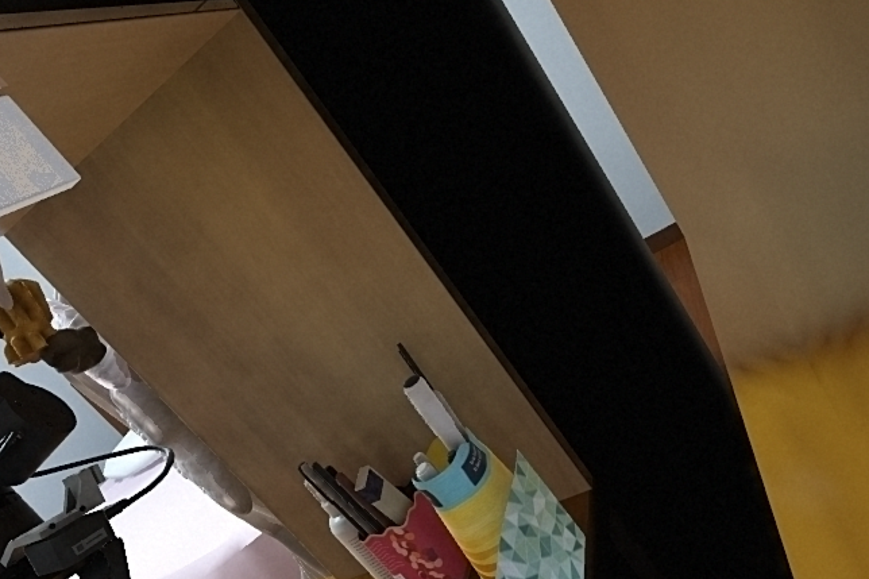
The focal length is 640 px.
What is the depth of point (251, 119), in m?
0.45
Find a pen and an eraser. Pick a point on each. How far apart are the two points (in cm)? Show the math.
Pen: pixel (423, 400), depth ≈ 44.3 cm
Eraser: pixel (397, 510), depth ≈ 52.5 cm
Difference across the image ≈ 10.3 cm
Depth difference = 52.5 − 44.3 = 8.2 cm
Straight-line distance = √(difference across the image² + depth difference²) = √(10.3² + 8.2²) = 13.2 cm
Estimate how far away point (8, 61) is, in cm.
27.4
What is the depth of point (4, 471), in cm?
48.9
